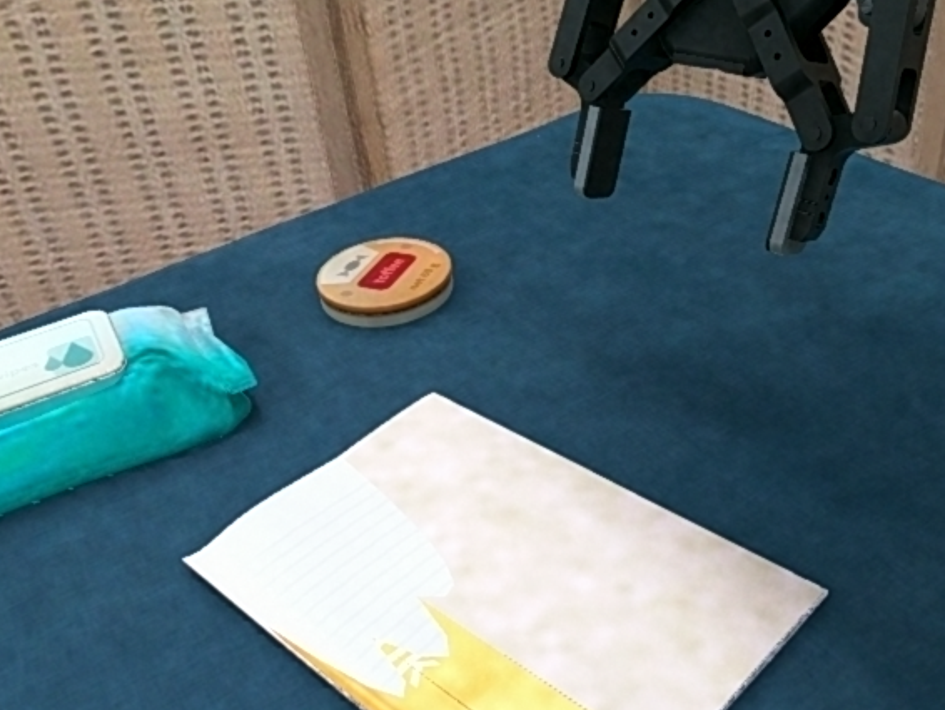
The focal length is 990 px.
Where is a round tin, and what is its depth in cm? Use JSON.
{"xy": [384, 266], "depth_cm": 58.0}
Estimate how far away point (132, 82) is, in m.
0.955
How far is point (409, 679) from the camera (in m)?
0.359
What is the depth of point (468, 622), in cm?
37.6
